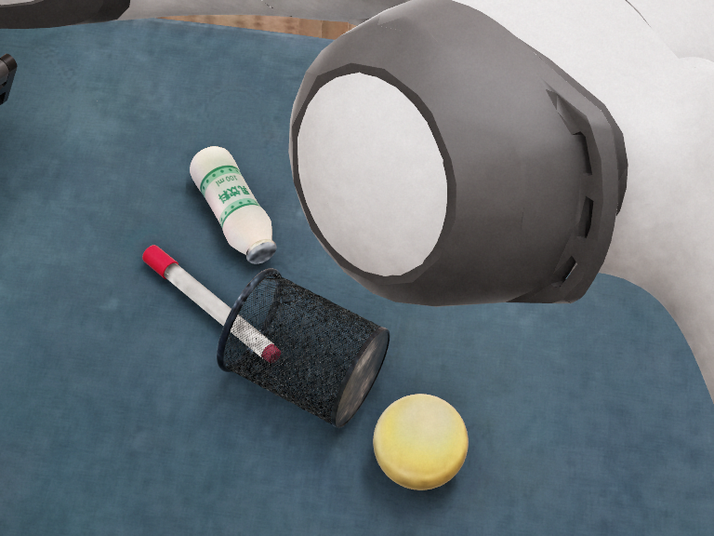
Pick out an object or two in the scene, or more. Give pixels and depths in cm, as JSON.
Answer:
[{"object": "black mesh pen cup", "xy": [375, 343], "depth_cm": 87.3}, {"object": "yellow rounded disc", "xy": [411, 424], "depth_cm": 83.3}]

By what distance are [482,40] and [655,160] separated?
0.215 ft

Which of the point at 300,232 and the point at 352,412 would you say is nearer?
the point at 352,412

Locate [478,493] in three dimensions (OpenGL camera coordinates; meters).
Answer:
(0.085, -0.158, -0.874)

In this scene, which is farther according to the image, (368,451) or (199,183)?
(199,183)

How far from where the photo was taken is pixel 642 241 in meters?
0.40

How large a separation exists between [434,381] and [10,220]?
1.220ft

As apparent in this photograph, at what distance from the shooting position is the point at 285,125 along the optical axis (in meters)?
1.09

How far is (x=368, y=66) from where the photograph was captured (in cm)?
38.9

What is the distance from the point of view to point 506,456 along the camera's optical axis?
89.4 cm

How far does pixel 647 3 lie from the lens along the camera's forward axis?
439 millimetres

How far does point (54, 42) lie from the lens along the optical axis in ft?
3.77

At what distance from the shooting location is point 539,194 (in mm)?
377

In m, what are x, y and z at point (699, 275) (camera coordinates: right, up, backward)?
(0.106, -0.002, -0.385)

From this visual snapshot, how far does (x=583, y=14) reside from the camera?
0.42 meters

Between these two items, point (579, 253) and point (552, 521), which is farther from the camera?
point (552, 521)

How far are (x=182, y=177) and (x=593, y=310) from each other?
0.36 metres

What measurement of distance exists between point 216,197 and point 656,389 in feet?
1.23
